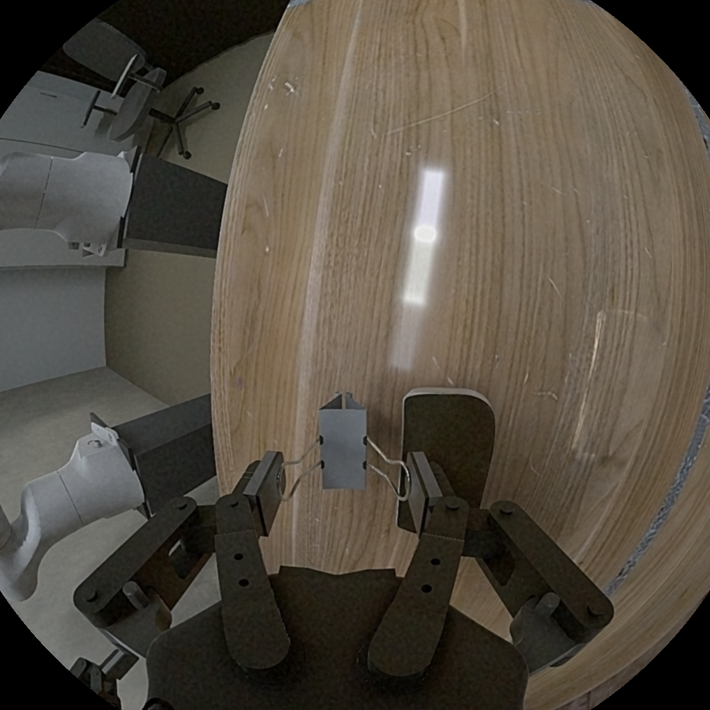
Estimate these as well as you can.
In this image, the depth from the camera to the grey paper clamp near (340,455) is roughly 15cm.
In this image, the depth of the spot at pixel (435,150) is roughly 17cm.
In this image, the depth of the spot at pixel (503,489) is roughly 19cm.
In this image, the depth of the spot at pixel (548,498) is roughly 18cm.
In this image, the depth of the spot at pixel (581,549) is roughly 17cm.
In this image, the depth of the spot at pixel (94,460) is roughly 34cm.
